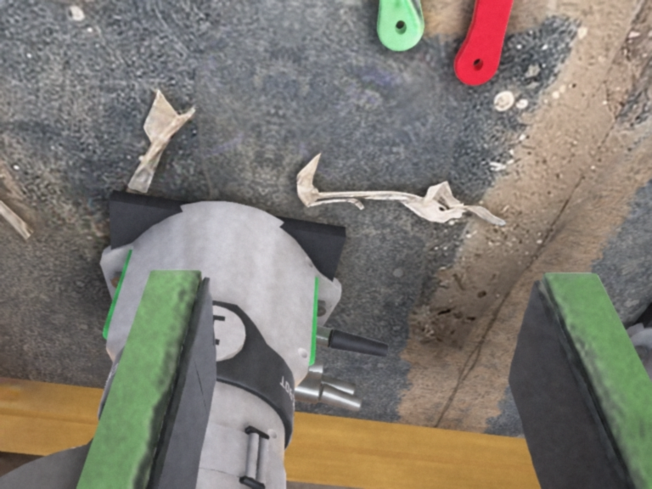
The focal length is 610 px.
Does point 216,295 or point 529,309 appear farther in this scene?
point 216,295

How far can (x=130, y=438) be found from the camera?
0.06 m

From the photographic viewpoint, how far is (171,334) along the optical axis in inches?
2.90

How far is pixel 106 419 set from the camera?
0.209 feet

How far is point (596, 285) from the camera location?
0.265 ft

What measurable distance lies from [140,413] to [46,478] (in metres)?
0.01

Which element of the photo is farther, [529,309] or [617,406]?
[529,309]

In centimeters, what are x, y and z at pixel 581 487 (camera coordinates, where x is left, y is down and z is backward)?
(-2.9, 2.7, -6.8)

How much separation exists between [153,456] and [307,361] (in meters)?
0.36

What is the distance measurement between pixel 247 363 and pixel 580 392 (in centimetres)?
29.9

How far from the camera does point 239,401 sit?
33.8 centimetres

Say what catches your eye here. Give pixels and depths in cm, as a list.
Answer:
- red utility knife [488, 52]: 35.5 cm
- green utility knife [410, 8]: 33.9 cm
- beige twisted strip [439, 204]: 43.4 cm

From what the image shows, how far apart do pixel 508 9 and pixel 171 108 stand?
21.1 centimetres

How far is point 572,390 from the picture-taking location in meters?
0.07

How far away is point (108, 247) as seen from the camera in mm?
460

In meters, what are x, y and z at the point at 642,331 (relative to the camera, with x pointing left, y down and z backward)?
(-0.267, 0.074, -0.512)

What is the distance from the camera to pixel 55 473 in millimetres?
63

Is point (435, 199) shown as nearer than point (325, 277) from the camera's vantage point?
Yes
